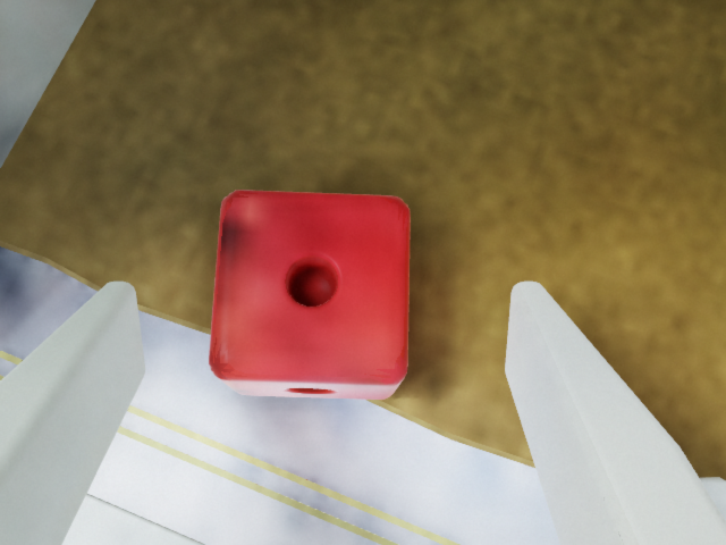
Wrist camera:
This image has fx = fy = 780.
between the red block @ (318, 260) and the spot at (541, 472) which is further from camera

the red block @ (318, 260)

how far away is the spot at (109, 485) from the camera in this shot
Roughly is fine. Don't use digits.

six inches

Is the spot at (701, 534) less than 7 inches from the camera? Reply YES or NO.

YES

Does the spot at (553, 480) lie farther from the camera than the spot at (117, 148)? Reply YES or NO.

NO

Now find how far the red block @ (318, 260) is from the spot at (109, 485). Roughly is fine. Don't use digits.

three inches

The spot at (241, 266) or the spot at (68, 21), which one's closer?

the spot at (241, 266)

